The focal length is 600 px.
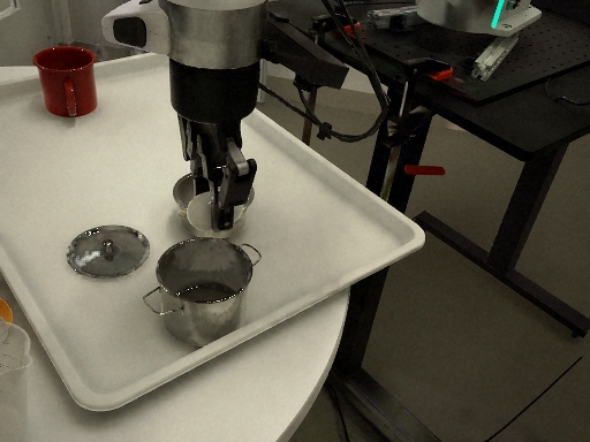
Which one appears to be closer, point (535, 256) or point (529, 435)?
point (529, 435)

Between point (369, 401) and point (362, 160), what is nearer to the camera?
point (369, 401)

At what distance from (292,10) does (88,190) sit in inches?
20.60

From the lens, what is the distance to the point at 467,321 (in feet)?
5.55

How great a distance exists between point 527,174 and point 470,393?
58.8 cm

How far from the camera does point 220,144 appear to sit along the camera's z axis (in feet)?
1.68

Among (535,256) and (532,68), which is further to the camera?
(535,256)

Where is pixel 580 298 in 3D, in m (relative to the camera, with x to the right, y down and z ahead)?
(0.866, 0.236, 1.814)

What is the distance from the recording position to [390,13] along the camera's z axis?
3.314 feet

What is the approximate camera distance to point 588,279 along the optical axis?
6.201 feet

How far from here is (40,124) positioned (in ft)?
2.98

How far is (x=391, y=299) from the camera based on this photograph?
1731mm

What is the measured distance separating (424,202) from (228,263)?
1.59 metres

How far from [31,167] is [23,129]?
10.7cm

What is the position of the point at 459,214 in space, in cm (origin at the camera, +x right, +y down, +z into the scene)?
(57.6, -2.2, 209.7)

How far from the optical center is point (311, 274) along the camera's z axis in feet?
2.32

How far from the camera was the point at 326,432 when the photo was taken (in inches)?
54.04
